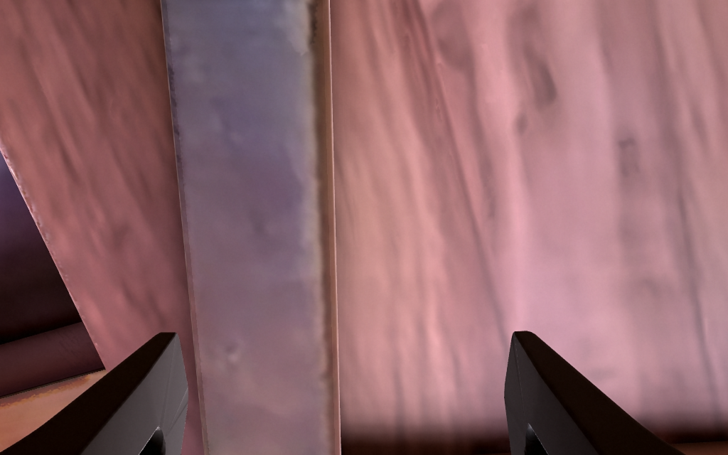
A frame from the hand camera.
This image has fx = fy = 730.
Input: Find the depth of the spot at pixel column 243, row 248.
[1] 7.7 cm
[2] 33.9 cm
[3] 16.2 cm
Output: [3]
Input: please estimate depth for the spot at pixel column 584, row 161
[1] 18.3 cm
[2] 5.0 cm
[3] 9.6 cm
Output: [1]
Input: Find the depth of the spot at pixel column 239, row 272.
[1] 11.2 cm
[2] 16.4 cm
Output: [2]
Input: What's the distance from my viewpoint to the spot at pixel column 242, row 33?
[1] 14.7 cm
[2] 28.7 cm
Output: [1]
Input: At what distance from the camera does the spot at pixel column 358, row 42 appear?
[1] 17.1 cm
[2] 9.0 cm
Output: [1]
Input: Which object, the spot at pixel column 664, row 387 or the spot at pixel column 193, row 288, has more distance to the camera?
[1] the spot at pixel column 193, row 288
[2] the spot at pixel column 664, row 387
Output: [2]
